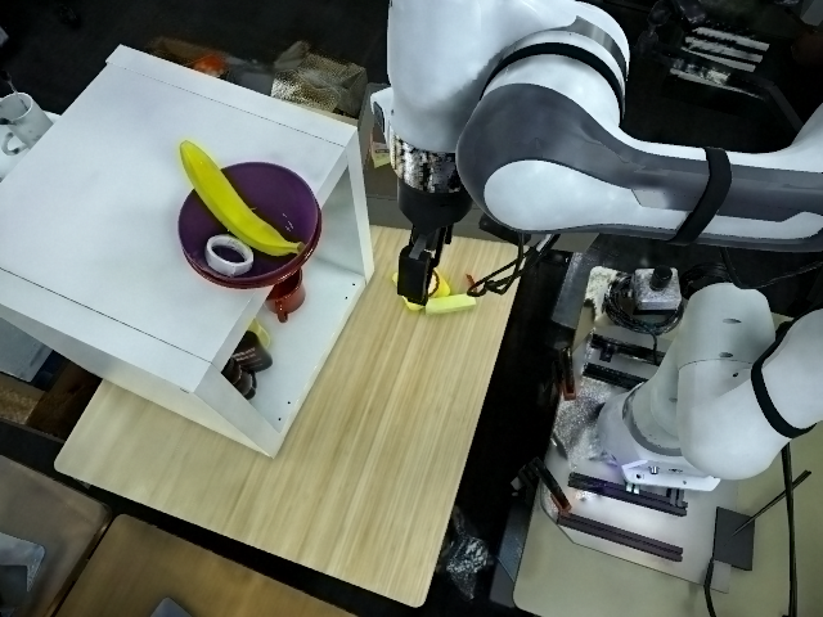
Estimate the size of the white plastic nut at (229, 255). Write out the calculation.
True span ~ 5.5 cm
Opposite edges: (206, 244), (251, 266)
Apparent span = sqrt((251 - 206)**2 + (266 - 244)**2) = 50 px
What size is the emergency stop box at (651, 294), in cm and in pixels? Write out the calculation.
True span ~ 9.1 cm
Opposite edges: (651, 268), (651, 314)
Apparent span = 314 - 268 = 46 px
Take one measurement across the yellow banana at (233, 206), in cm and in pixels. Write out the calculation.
True span ~ 14.9 cm
Opposite edges: (181, 158), (285, 254)
Apparent span = sqrt((285 - 181)**2 + (254 - 158)**2) = 142 px
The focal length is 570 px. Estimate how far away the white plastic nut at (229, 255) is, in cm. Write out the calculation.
Distance = focal length * true span / apparent span = 570 * 5.5 / 50 = 62.7 cm
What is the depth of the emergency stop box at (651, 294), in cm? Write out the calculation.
Distance = focal length * true span / apparent span = 570 * 9.1 / 46 = 112.8 cm
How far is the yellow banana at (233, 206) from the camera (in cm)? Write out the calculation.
Distance = focal length * true span / apparent span = 570 * 14.9 / 142 = 59.8 cm
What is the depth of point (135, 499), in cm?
97.6
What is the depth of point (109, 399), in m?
1.05
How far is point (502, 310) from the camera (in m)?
1.12
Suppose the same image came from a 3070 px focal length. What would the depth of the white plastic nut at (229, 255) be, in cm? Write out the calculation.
Distance = focal length * true span / apparent span = 3070 * 5.5 / 50 = 337.7 cm
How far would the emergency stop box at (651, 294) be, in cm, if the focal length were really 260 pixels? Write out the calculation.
Distance = focal length * true span / apparent span = 260 * 9.1 / 46 = 51.4 cm
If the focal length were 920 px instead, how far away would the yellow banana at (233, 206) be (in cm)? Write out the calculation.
Distance = focal length * true span / apparent span = 920 * 14.9 / 142 = 96.5 cm
